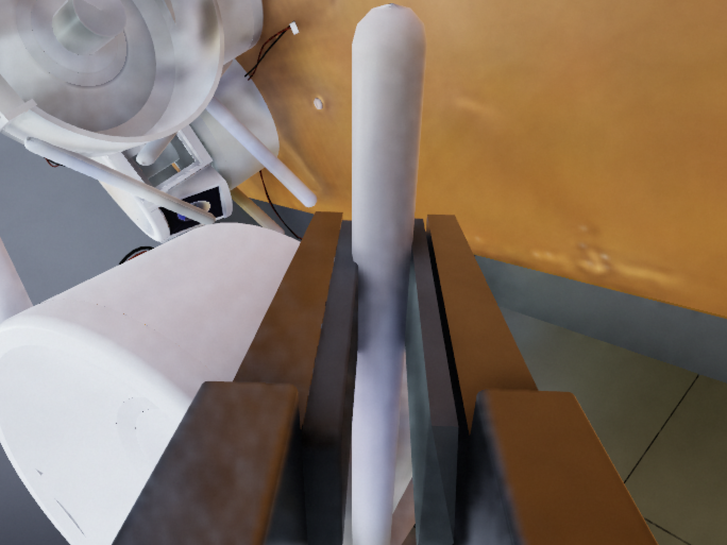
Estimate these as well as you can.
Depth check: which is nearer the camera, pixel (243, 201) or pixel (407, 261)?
pixel (407, 261)
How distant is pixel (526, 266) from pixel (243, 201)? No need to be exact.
10 in
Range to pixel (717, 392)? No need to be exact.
45 in
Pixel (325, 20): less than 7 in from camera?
nope
